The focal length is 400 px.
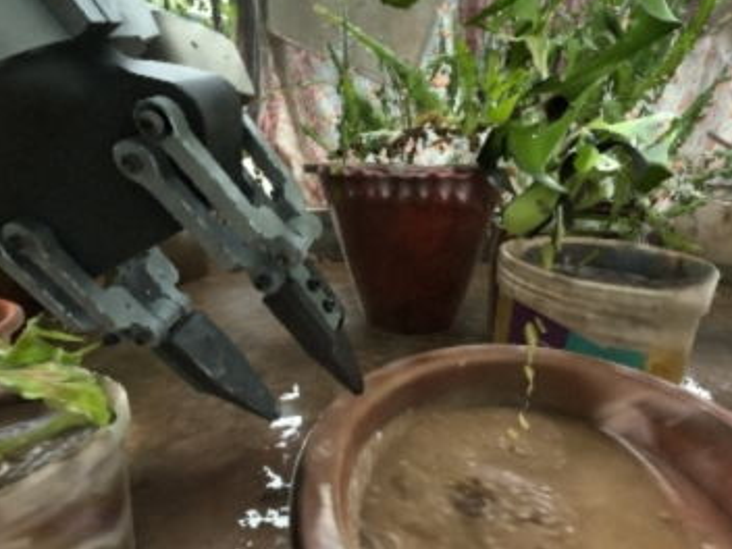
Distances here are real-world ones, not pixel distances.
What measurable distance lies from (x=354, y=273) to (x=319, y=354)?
487 millimetres

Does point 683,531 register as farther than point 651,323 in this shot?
No

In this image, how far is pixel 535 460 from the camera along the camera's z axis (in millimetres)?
194

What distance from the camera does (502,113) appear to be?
0.22 metres

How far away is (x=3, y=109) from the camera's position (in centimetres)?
11.3

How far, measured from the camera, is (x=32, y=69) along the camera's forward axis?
10.9 centimetres

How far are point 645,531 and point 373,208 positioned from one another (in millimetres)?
449

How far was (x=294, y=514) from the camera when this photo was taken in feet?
0.45

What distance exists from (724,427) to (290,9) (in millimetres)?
1129

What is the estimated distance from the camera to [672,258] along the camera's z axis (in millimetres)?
391

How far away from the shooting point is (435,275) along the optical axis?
0.57 metres

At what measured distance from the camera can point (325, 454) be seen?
16.4cm

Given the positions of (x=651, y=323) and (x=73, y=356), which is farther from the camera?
(x=651, y=323)

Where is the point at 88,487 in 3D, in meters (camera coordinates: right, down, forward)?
(-0.145, 0.116, 0.230)

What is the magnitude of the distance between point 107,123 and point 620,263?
503 millimetres

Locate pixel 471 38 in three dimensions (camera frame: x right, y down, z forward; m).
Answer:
(0.280, -0.583, 1.006)
